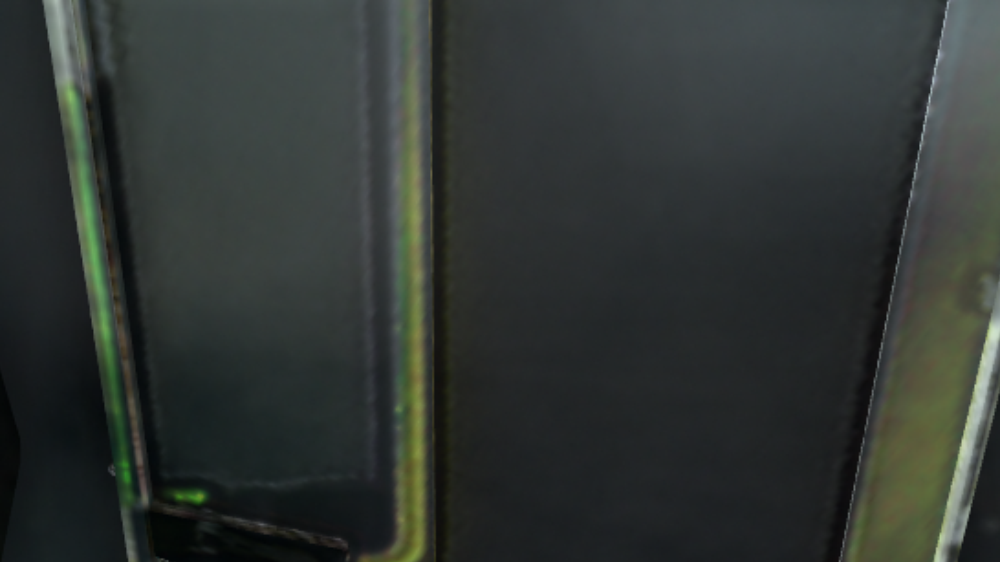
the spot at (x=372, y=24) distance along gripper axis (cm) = 0.5
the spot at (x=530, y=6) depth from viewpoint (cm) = 9.0
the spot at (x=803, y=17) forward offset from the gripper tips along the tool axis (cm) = 0.5
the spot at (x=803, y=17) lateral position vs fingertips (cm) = 1.4 to the right
